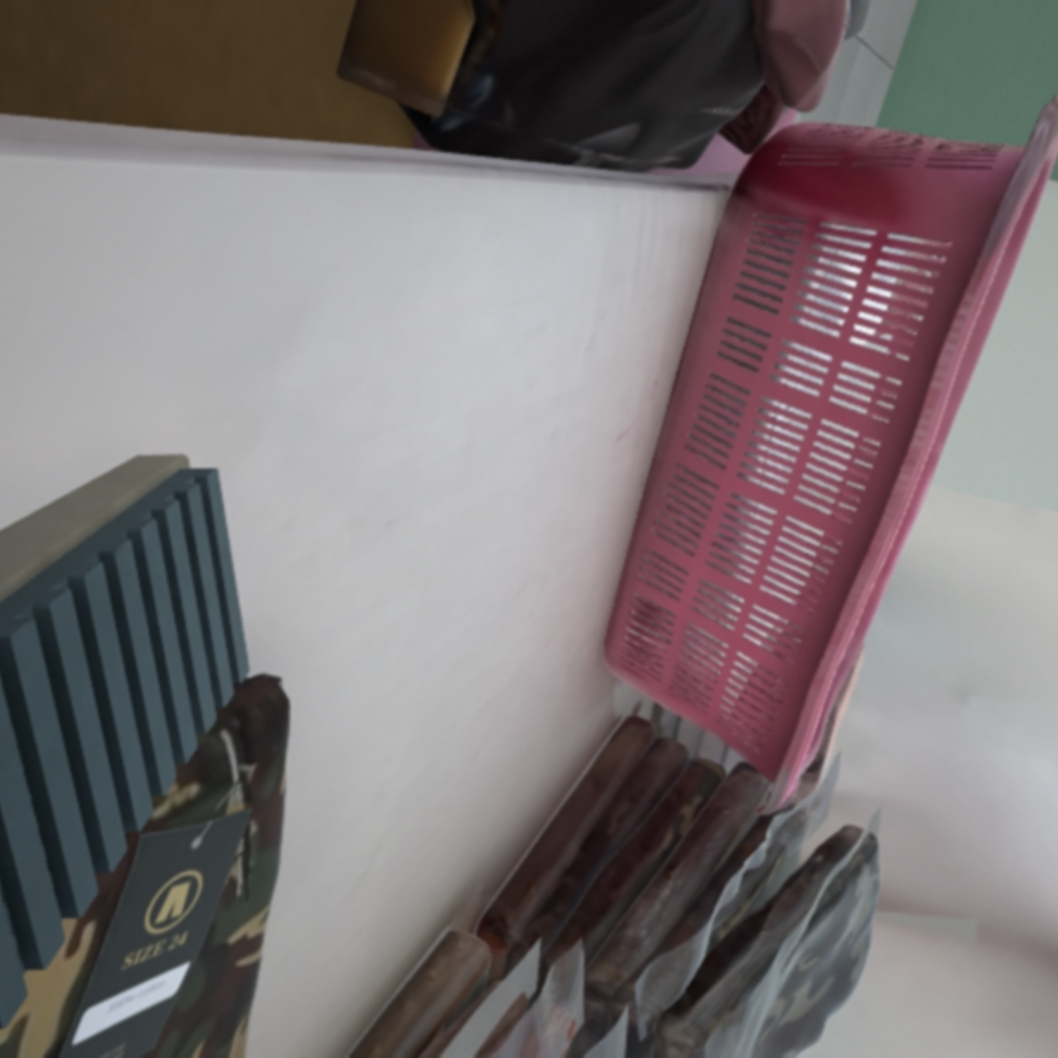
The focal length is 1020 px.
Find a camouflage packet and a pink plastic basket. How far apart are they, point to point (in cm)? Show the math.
Camouflage packet: pixel (816, 954), depth: about 82.7 cm
Pink plastic basket: pixel (807, 186), depth: about 61.8 cm
Difference in the image plane: about 55.4 cm
Depth difference = 82.7 - 61.8 = 20.9 cm
Straight-line distance = sqrt(difference in the image plane^2 + depth difference^2) = sqrt(55.4^2 + 20.9^2) = 59.2 cm
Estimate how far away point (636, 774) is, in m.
0.894
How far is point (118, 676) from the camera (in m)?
0.067
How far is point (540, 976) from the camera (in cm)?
73.2
